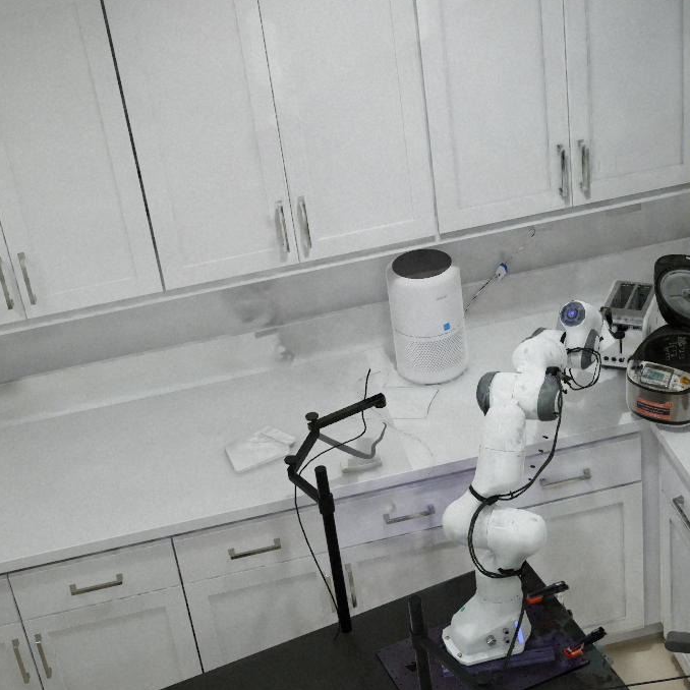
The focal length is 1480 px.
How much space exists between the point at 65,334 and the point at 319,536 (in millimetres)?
989

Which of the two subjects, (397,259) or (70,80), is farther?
(397,259)

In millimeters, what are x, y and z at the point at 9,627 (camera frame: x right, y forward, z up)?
(-936, 4134, -788)

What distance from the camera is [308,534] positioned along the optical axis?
417.8 centimetres

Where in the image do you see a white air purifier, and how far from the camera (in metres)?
(432, 277), 4.267 metres

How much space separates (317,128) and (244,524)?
1.11 meters

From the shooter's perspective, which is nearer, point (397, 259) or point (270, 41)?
point (270, 41)

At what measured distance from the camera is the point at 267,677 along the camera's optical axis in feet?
12.39

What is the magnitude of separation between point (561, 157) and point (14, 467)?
5.960 ft

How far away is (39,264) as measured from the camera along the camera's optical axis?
3939mm

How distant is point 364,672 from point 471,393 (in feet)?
3.25

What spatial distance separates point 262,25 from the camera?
3736 mm

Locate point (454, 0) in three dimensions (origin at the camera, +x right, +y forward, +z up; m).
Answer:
(0.281, 3.794, 0.884)

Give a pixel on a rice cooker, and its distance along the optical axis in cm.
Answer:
(672, 275), 412.3 cm

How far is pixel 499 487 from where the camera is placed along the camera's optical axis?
11.500 feet

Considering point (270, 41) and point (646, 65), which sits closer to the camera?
point (270, 41)

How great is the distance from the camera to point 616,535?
14.503 ft

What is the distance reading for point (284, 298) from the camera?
178.15 inches

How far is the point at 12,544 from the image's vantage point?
4.04m
